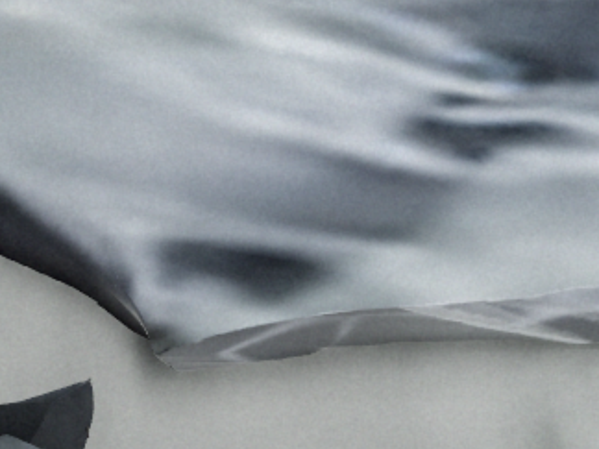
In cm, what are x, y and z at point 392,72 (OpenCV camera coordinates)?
(2.3, -3.7, 26.5)

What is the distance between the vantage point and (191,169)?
9.81 inches

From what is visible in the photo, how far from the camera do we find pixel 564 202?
9.49 inches

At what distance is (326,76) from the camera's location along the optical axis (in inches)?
10.34

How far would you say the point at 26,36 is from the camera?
0.257 metres

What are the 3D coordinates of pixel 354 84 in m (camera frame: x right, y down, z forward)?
(0.013, -0.034, 0.262)

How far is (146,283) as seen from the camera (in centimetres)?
24.1

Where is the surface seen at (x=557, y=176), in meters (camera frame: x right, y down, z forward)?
(0.058, -0.011, 0.245)

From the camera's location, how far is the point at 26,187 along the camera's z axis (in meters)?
0.250

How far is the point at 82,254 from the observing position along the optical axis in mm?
250

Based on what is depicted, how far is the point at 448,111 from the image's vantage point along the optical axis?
0.849ft

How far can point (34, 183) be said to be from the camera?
0.819ft
